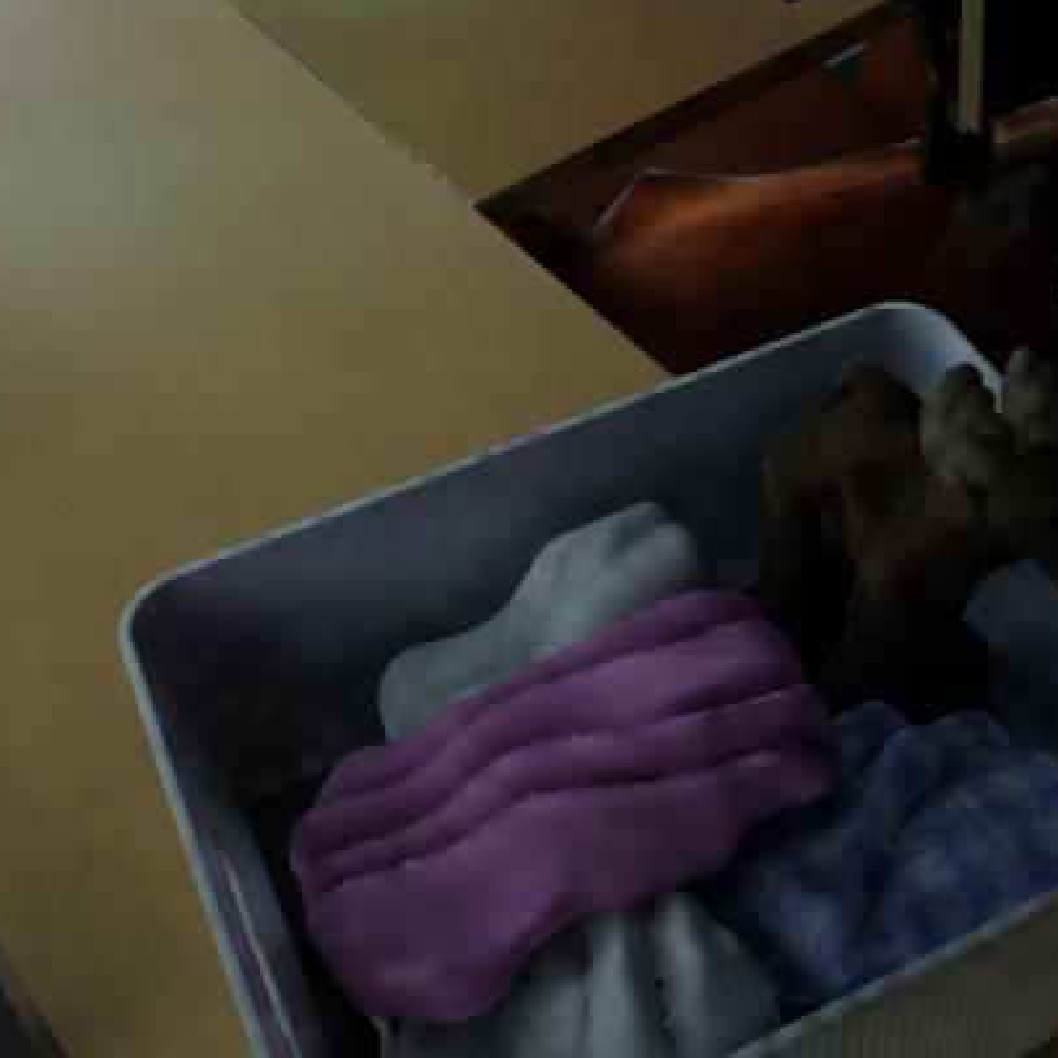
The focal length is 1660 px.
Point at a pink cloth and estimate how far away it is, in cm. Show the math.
Position in the image: (456, 861)
Edge pixels: (314, 945), (797, 653)
Size in pixels = sqrt((797 - 314)^2 + (945 - 653)^2) = 564 px
Real size: about 20.7 cm
Depth = focal length * real size / size in pixels = 1660 * 20.7 / 564 = 60.9 cm
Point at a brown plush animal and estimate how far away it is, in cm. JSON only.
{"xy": [926, 554], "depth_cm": 67.9}
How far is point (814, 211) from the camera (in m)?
1.03
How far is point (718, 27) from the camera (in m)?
1.22
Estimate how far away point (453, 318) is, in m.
1.01
